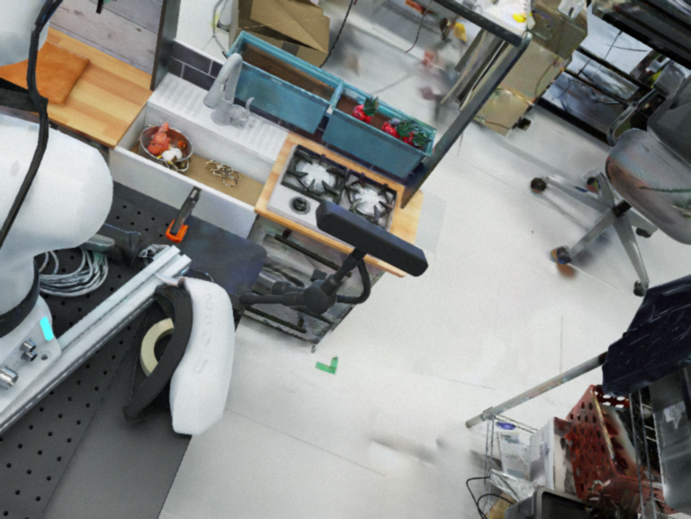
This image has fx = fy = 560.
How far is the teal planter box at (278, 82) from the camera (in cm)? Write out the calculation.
Real size ≈ 14.6 cm
Edges: (264, 111), (292, 55)
Apparent size = √((292 − 264)² + (111 − 55)²) = 63 px
Distance = focal length × real size ÷ apparent size = 560 × 14.6 ÷ 63 = 129.8 cm
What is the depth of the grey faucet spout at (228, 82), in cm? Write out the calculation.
Real size ≈ 12.4 cm
Edges: (213, 108), (242, 59)
Apparent size = √((242 − 213)² + (108 − 59)²) = 57 px
Distance = focal length × real size ÷ apparent size = 560 × 12.4 ÷ 57 = 121.8 cm
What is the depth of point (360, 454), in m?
1.664
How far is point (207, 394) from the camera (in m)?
0.774
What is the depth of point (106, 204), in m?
0.503
